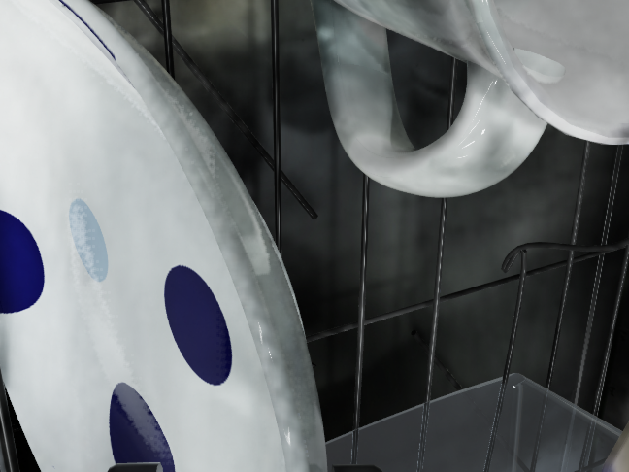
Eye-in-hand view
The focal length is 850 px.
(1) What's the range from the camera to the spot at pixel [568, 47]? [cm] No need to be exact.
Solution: About 17 cm.
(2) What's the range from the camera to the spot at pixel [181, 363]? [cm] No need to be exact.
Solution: About 16 cm.
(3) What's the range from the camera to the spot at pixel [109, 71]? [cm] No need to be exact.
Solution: About 14 cm.
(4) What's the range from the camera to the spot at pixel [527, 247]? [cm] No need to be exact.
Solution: About 28 cm.
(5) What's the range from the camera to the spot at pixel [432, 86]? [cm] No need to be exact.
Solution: About 29 cm.
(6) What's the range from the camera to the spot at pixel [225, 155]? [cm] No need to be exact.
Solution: About 12 cm.
